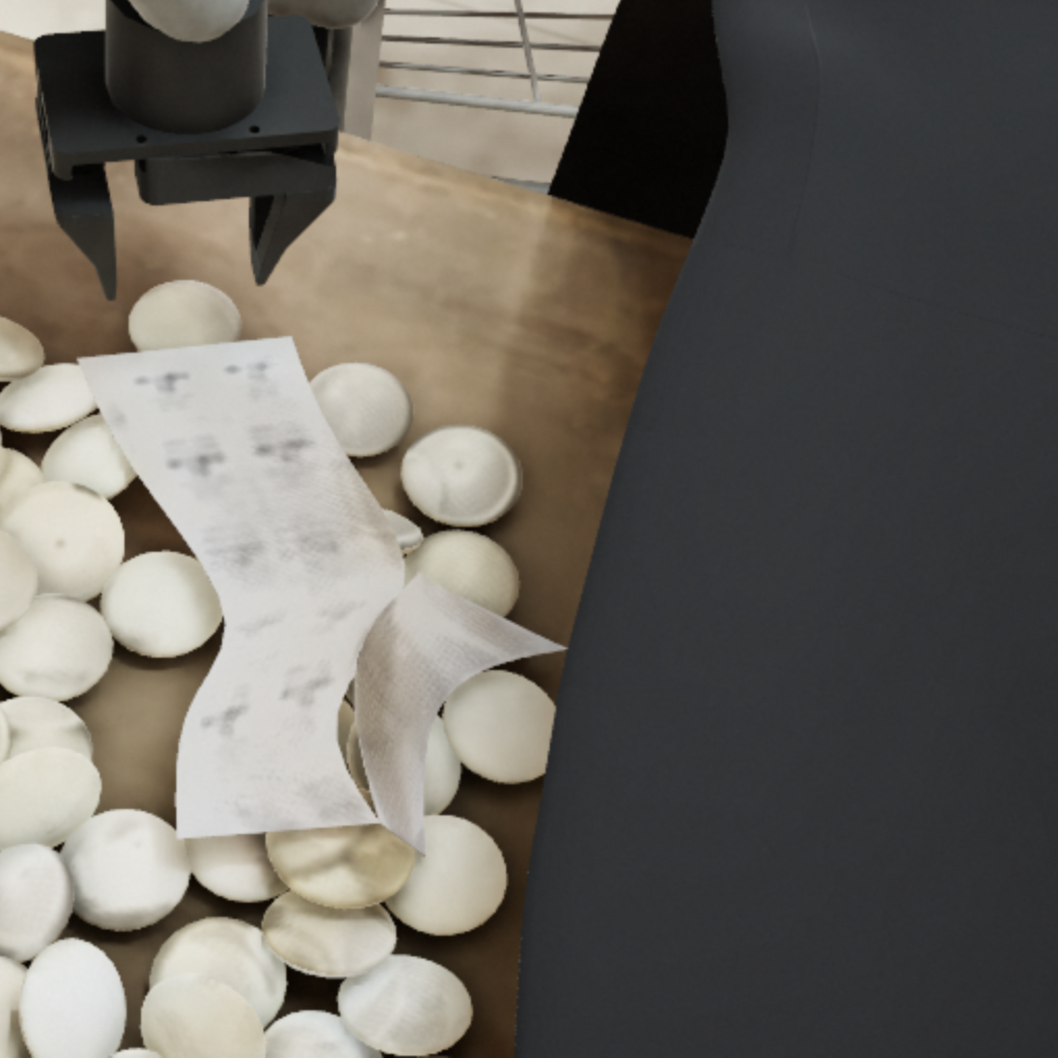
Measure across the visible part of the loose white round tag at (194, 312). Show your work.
True span ≈ 4.3 cm
Edges: (128, 319), (236, 308)
Span in the image = √((236 - 128)² + (319 - 308)²) = 109 px
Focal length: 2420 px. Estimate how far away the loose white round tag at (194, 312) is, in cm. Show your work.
Distance from the camera = focal length · true span / span in the image = 2420 · 4.3 / 109 = 95.5 cm
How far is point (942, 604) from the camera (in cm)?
64.4
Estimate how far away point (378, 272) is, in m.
1.015
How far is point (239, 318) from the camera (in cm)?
97.7
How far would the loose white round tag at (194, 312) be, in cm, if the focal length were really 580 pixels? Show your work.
Distance from the camera = focal length · true span / span in the image = 580 · 4.3 / 109 = 22.9 cm
